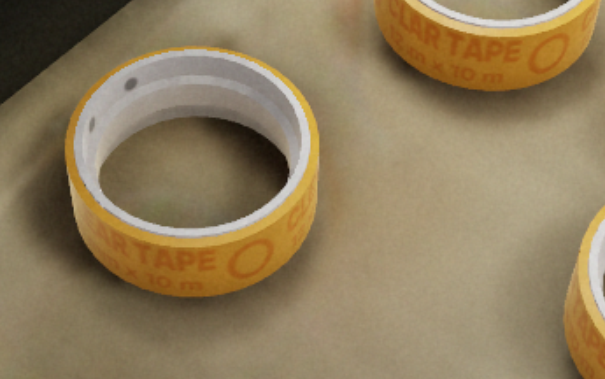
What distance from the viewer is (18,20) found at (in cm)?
22.6

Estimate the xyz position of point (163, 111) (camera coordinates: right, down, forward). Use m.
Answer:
(-0.020, -0.011, 0.235)

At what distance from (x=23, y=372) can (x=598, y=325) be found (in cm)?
7.5

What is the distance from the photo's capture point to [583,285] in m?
0.206

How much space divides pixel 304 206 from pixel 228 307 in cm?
1.7

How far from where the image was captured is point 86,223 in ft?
0.712

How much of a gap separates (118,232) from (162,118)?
3.1cm

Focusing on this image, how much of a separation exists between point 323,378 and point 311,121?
0.035m

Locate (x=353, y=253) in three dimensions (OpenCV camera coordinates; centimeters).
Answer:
(0.7, 0.9, 22.4)

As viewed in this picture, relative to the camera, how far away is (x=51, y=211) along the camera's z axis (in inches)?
8.95

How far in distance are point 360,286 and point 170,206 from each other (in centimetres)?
3.0

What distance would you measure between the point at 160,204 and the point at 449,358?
47 mm

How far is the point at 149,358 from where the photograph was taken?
0.701ft

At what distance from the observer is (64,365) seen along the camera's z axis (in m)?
0.213

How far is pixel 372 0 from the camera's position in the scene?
25.2 centimetres

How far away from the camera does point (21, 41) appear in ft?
0.753

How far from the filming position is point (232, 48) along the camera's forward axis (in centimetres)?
24.6

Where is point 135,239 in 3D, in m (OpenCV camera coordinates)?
(-0.022, 0.006, 0.210)
